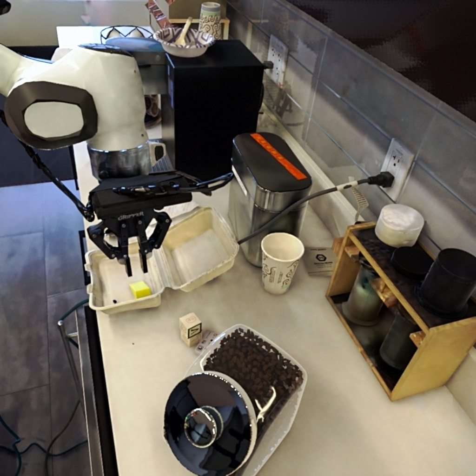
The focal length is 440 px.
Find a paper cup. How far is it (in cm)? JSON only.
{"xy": [283, 248], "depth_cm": 96.2}
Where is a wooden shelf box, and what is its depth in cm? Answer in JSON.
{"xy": [453, 340], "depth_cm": 69.7}
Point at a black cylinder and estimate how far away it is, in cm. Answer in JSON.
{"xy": [455, 277], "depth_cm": 64.6}
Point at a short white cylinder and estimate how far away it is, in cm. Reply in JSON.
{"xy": [395, 222], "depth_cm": 79.5}
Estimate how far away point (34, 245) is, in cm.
224.3
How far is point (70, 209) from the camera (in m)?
2.484
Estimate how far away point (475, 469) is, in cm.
71.1
